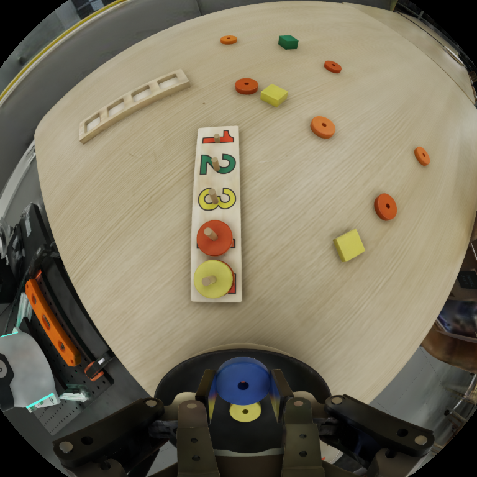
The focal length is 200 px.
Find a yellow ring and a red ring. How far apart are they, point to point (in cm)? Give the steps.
Yellow ring: pixel (223, 284), depth ≈ 18.2 cm
Red ring: pixel (223, 238), depth ≈ 20.0 cm
Gap across the image ≈ 4.2 cm
Depth gap = 20.0 - 18.2 = 1.8 cm
Total distance = √(gap across the image² + depth gap²) = √(4.2² + 1.8²) = 4.6 cm
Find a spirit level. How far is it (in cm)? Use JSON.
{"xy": [31, 292], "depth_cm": 23.7}
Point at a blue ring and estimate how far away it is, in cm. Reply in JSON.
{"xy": [258, 372], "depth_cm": 10.9}
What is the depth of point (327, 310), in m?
0.207
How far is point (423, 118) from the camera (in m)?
0.260
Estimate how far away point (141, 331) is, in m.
0.207
